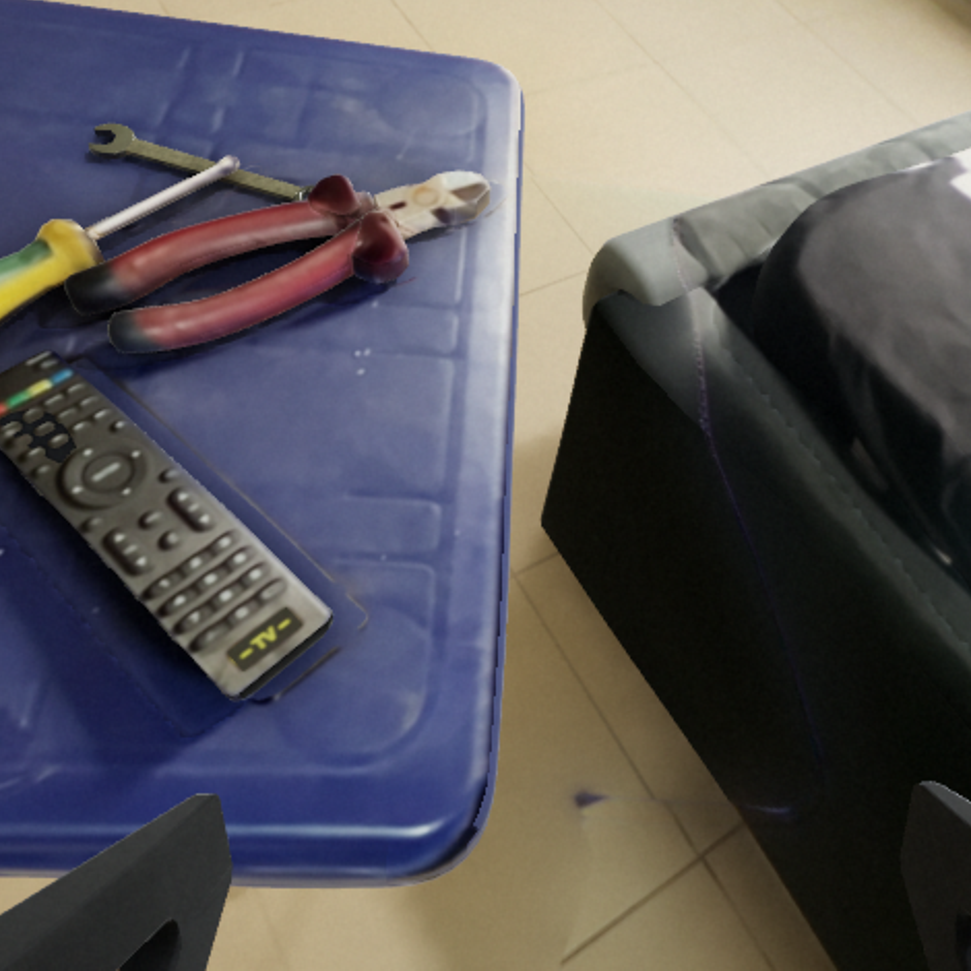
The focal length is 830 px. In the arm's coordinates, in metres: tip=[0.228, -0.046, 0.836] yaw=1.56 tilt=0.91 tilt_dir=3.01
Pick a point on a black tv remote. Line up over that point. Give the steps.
Black tv remote: pixel (203, 544)
Going straight down, the gripper lands at: (438, 949)
Offset right in the image: about -0.106 m
Offset up in the image: about 0.116 m
Image right, in the arm's axes = (cos(yaw), sin(yaw)) = (cos(1.56), sin(1.56)) = (0.011, 1.000)
Image up, in the arm's axes = (-sin(yaw), cos(yaw)) = (-1.000, 0.011)
Move = offset right * image right + offset up * image up = -0.106 * (0.011, 1.000) + 0.116 * (-1.000, 0.011) = (-0.117, -0.105) m
Target = tip + move = (0.228, -0.046) + (-0.117, -0.105) = (0.111, -0.151) m
Length of the move = sqrt((-0.117)^2 + (-0.105)^2) = 0.157 m
Already lined up (within 0.02 m)? 0.157 >= 0.02, so no
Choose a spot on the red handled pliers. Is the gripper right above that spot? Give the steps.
Red handled pliers: pixel (341, 213)
Going straight down, the gripper lands at: (438, 949)
Offset right in the image: about -0.080 m
Offset up in the image: about 0.287 m
Image right, in the arm's axes = (cos(yaw), sin(yaw)) = (cos(1.56), sin(1.56)) = (0.011, 1.000)
Image up, in the arm's axes = (-sin(yaw), cos(yaw)) = (-1.000, 0.011)
Move = offset right * image right + offset up * image up = -0.080 * (0.011, 1.000) + 0.287 * (-1.000, 0.011) = (-0.288, -0.077) m
Target = tip + move = (0.228, -0.046) + (-0.288, -0.077) = (-0.060, -0.123) m
Length of the move = sqrt((-0.288)^2 + (-0.077)^2) = 0.298 m
Lined up (within 0.02 m)? 0.298 >= 0.02, so no
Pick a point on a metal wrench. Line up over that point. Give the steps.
Metal wrench: pixel (131, 147)
Going straight down, the gripper lands at: (438, 949)
Offset right in the image: about -0.189 m
Offset up in the image: about 0.331 m
Image right, in the arm's axes = (cos(yaw), sin(yaw)) = (cos(1.56), sin(1.56)) = (0.011, 1.000)
Image up, in the arm's axes = (-sin(yaw), cos(yaw)) = (-1.000, 0.011)
Move = offset right * image right + offset up * image up = -0.189 * (0.011, 1.000) + 0.331 * (-1.000, 0.011) = (-0.333, -0.185) m
Target = tip + move = (0.228, -0.046) + (-0.333, -0.185) = (-0.105, -0.231) m
Length of the move = sqrt((-0.333)^2 + (-0.185)^2) = 0.381 m
Already lined up (within 0.02 m)? 0.381 >= 0.02, so no
